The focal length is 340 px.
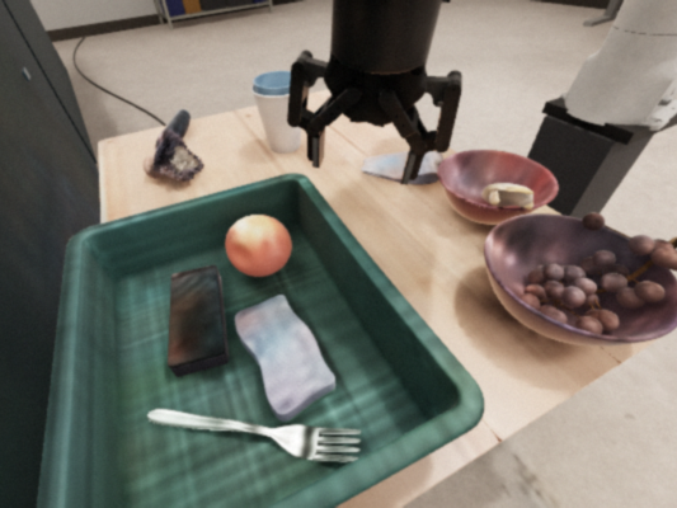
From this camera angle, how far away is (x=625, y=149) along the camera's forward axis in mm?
681

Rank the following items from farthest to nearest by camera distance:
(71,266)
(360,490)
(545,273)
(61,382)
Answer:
(545,273) → (71,266) → (61,382) → (360,490)

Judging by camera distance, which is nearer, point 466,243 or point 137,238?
point 137,238

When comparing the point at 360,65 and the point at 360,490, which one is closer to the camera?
the point at 360,490

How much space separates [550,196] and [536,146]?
1.348 feet

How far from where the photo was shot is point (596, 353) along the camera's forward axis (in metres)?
0.34

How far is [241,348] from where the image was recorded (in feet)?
1.09

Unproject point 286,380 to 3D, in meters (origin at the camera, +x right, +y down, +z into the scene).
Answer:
(-0.046, 0.109, 0.288)

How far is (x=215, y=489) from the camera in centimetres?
25.0

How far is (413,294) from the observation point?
0.39 metres

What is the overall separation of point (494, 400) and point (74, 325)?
0.37 m

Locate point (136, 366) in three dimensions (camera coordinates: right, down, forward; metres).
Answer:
(-0.200, 0.111, 0.318)

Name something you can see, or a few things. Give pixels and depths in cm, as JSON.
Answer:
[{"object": "grapes", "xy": [607, 321], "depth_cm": 32.5}, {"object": "steel fork", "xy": [296, 445], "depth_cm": 27.0}, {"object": "round fruit", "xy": [252, 254], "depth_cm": 35.1}]

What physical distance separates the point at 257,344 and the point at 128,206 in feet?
1.19

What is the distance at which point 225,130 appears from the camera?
2.301ft

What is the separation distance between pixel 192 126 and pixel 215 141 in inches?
4.09

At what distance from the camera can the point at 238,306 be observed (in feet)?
1.22

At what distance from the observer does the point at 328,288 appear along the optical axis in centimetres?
39.0
